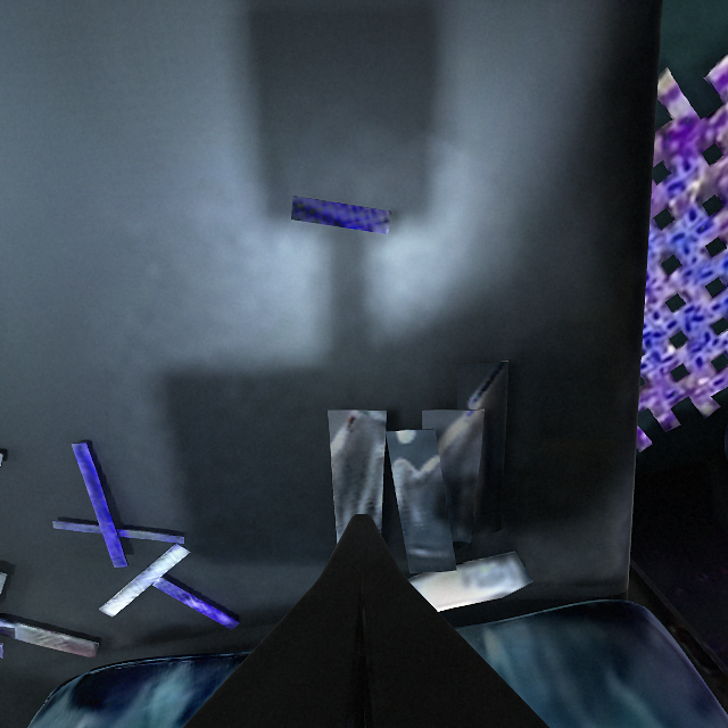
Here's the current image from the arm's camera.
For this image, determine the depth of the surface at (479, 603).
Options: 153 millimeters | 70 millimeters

153 millimeters

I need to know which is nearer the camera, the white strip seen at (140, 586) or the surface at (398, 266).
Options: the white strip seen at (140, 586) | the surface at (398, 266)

the surface at (398, 266)

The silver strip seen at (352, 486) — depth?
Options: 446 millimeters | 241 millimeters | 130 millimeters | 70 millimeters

130 millimeters

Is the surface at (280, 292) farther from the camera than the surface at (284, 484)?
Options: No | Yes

No

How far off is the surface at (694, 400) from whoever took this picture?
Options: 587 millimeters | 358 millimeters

358 millimeters

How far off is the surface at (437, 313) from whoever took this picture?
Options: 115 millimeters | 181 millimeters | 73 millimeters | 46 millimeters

115 millimeters

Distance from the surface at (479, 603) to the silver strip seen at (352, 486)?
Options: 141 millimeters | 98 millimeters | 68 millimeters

68 millimeters

